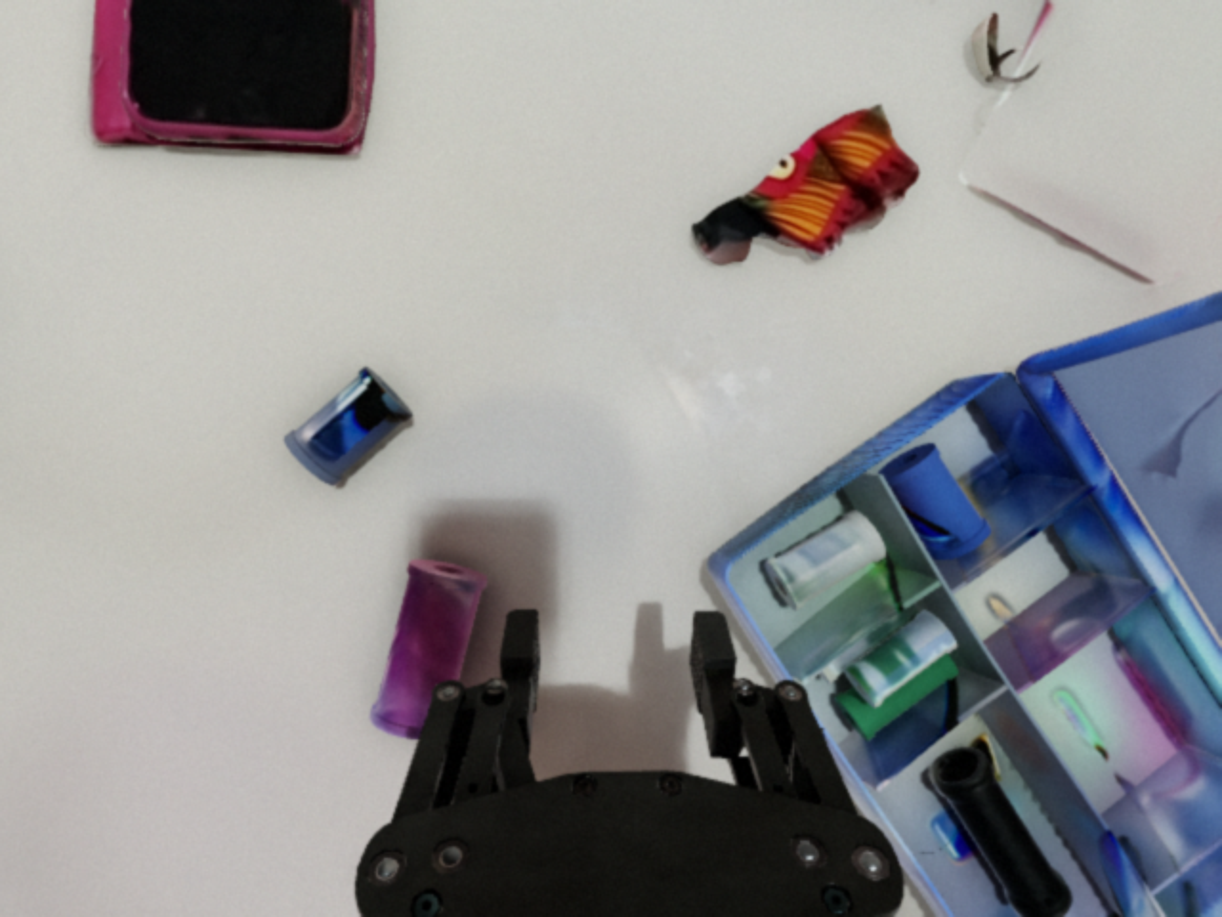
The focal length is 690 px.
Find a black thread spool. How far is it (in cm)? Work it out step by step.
Position in the image: (974, 799)
Endpoints: (979, 849), (1023, 821)
Apparent size = √((1023 - 979)² + (849 - 821)²) = 52 px
Real size ≈ 1.8 cm
Distance from the camera = focal length × real size / apparent size = 690 × 1.8 / 52 = 23.9 cm
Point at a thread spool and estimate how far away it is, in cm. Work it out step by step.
Position in the image: (415, 646)
Endpoints: (405, 736), (450, 563)
Apparent size = √((450 - 405)² + (736 - 563)²) = 179 px
Real size ≈ 5.5 cm
Distance from the camera = focal length × real size / apparent size = 690 × 5.5 / 179 = 21.2 cm
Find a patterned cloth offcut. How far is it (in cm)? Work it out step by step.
Position in the image: (850, 172)
Endpoints: (713, 263), (898, 145)
Apparent size = √((898 - 713)² + (263 - 145)²) = 219 px
Real size ≈ 7.5 cm
Distance from the camera = focal length × real size / apparent size = 690 × 7.5 / 219 = 23.6 cm
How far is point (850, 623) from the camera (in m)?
0.223
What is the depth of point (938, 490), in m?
0.229
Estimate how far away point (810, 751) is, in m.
0.140
